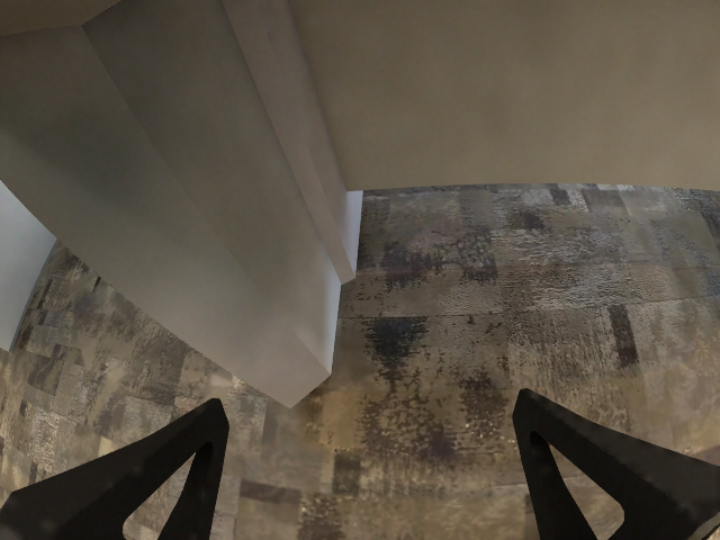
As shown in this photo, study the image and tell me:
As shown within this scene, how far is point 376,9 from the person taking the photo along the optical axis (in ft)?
1.86

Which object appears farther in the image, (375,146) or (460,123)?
(375,146)

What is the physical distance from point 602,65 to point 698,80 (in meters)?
0.32

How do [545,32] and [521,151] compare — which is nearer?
[545,32]

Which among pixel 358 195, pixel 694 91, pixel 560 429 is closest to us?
pixel 560 429

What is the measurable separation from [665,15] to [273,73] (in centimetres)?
85.9

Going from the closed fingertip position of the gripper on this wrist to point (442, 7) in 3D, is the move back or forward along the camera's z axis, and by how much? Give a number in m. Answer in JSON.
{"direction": "forward", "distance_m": 0.441}

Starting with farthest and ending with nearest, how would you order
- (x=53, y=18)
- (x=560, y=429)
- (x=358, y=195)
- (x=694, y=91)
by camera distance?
1. (x=358, y=195)
2. (x=694, y=91)
3. (x=53, y=18)
4. (x=560, y=429)

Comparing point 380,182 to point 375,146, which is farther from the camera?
point 380,182

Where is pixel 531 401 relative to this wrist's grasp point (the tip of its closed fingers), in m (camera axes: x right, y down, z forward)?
(0.049, -0.007, -0.013)

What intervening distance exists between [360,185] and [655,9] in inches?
36.29

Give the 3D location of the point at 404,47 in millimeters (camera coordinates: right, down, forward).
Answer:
(94, -468, 638)

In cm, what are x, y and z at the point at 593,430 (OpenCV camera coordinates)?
(5.7, 3.9, 6.7)

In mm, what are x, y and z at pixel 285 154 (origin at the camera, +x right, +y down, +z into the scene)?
(-151, -232, 675)

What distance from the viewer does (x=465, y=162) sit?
2.937ft

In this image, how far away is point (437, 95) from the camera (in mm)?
731

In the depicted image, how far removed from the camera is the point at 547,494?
0.259ft

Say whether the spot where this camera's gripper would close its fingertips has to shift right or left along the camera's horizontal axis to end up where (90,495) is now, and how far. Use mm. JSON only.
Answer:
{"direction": "left", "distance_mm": 55}

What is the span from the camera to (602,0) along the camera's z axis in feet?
1.48

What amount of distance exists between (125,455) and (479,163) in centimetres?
97.2

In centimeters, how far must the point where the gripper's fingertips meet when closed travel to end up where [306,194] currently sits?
71.5

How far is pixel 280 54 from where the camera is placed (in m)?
0.54

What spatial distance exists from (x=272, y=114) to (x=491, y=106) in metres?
0.50

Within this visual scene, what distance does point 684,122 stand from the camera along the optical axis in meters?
0.62

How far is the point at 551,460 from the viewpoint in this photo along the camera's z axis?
0.09 m

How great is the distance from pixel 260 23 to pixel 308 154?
0.973 feet

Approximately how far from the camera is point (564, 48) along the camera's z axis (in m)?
0.57
